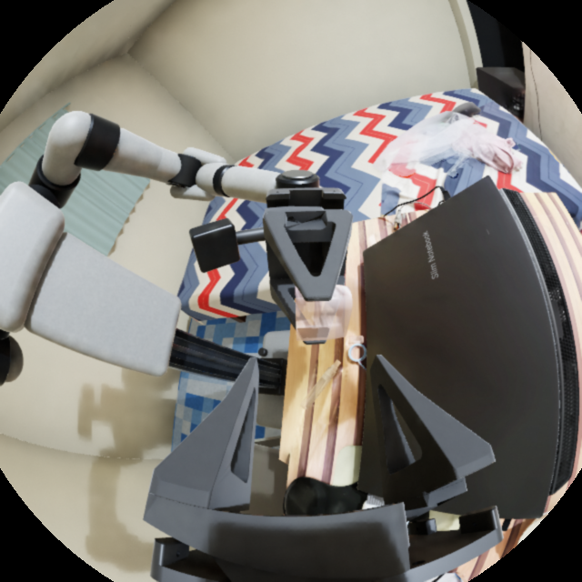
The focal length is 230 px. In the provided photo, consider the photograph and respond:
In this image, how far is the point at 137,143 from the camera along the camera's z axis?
28.3 centimetres

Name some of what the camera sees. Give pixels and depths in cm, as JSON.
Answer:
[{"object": "translucent plastic container", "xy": [316, 323], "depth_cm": 13.6}, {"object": "pale pink cloth", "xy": [487, 148], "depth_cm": 50.5}, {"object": "sheer white fabric", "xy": [424, 139], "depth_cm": 68.9}, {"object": "clear slender tube", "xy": [311, 397], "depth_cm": 31.1}]

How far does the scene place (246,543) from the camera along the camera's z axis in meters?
0.033

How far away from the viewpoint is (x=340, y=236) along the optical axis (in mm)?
152

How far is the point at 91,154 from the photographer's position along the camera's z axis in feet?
0.697

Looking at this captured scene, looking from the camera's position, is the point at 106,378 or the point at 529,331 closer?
the point at 529,331

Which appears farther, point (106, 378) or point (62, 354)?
point (106, 378)

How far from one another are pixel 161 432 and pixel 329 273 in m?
1.887

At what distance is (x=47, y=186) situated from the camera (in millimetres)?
195

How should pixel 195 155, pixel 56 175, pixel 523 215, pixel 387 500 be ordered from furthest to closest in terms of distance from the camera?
1. pixel 195 155
2. pixel 56 175
3. pixel 523 215
4. pixel 387 500

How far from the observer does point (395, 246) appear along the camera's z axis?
0.973 feet

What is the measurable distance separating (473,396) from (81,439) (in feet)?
5.864

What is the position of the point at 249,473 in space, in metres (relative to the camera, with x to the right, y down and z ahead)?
(-0.019, 0.086, 0.086)

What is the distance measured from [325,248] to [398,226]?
0.783 ft

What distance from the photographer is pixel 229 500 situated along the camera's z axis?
0.178ft

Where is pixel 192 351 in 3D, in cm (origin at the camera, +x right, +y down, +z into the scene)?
(-25.8, 15.8, 56.4)

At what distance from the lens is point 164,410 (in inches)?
55.98

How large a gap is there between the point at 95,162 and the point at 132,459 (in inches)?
69.43
